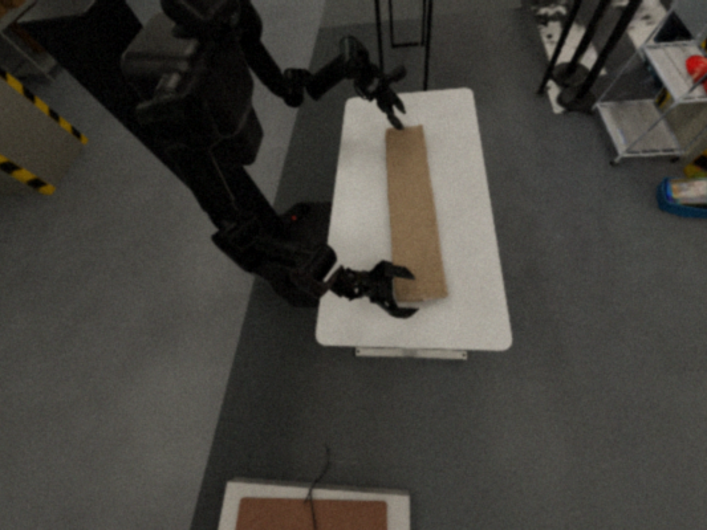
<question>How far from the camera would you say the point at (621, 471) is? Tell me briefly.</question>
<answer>Depth: 1.21 meters.</answer>
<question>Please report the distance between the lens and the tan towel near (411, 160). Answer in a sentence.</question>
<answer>I'd estimate 1.15 meters.</answer>
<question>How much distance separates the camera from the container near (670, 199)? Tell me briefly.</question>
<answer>Around 1.64 meters.</answer>
